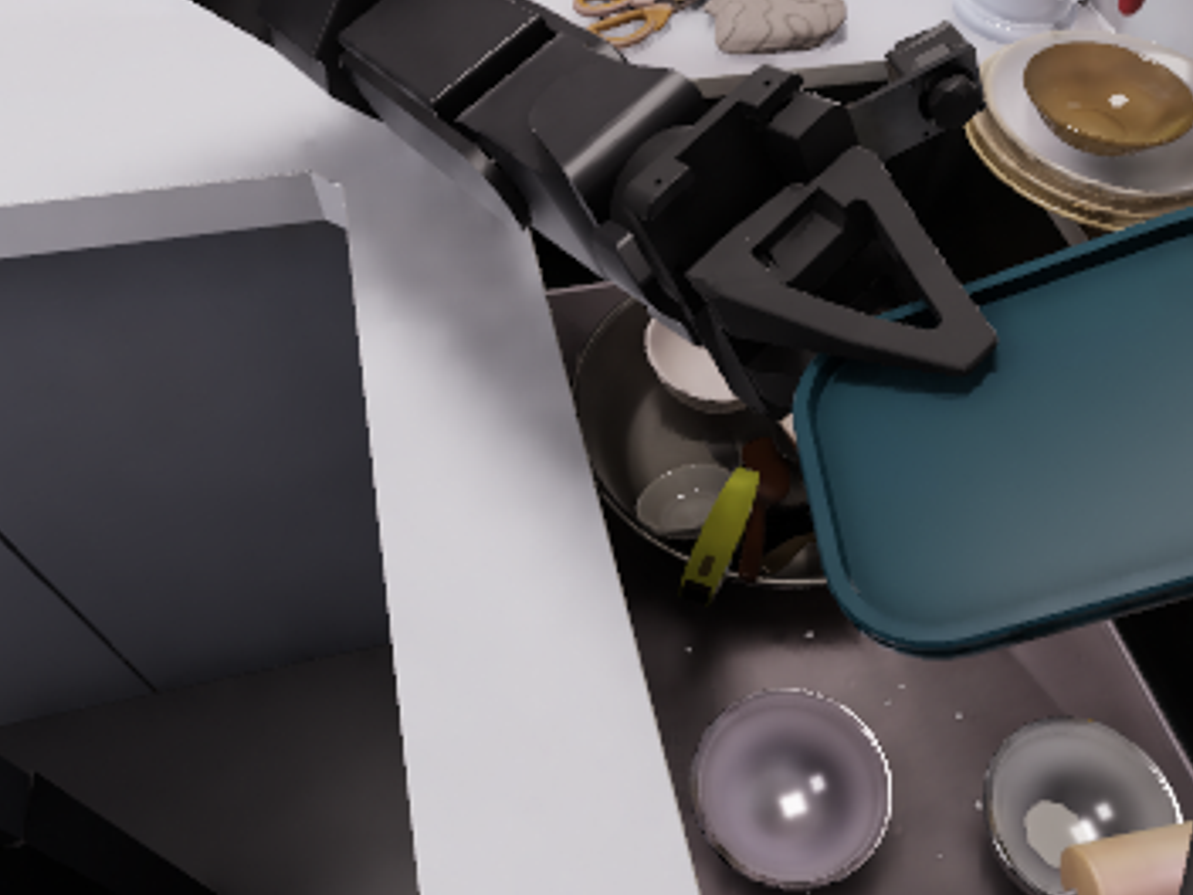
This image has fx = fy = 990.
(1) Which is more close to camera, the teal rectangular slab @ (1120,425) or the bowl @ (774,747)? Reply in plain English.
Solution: That's the teal rectangular slab.
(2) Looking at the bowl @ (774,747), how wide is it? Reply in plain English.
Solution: About 117 mm, judging by the image.
